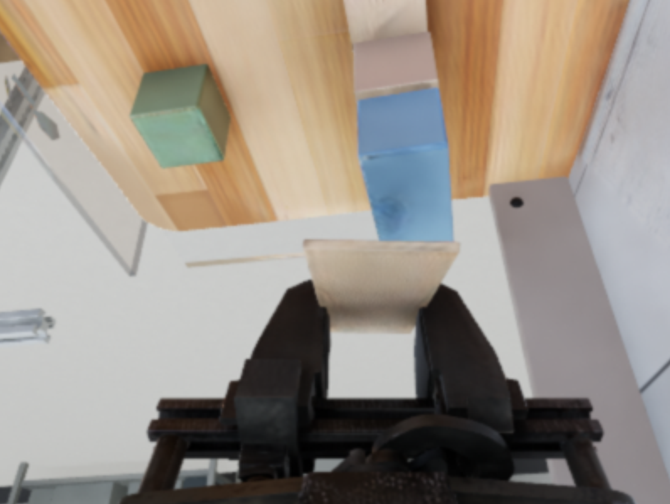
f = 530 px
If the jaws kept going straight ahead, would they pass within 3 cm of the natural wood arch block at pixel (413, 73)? Nope.
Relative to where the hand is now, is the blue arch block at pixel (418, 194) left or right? right
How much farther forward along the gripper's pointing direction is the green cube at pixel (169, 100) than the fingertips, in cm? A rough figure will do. 9
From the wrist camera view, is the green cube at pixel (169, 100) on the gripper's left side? Yep.
